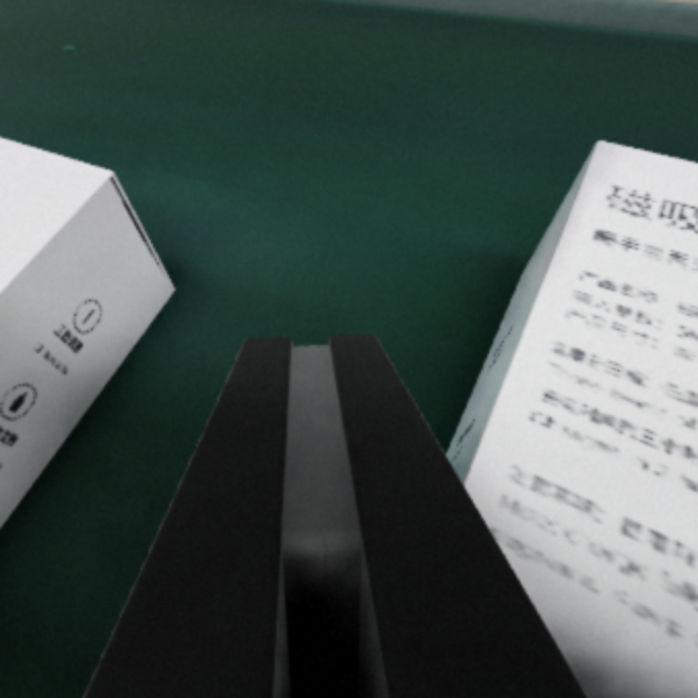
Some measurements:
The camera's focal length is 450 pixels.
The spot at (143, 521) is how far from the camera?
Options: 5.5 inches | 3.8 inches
3.8 inches
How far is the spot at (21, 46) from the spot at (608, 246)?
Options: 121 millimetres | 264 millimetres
264 millimetres
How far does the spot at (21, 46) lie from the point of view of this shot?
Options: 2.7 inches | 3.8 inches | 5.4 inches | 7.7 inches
7.7 inches
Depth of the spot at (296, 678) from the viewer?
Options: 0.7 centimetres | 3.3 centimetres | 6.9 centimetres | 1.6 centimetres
3.3 centimetres
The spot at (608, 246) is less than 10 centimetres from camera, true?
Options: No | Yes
Yes
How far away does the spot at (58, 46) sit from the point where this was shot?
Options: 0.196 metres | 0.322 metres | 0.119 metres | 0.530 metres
0.196 metres
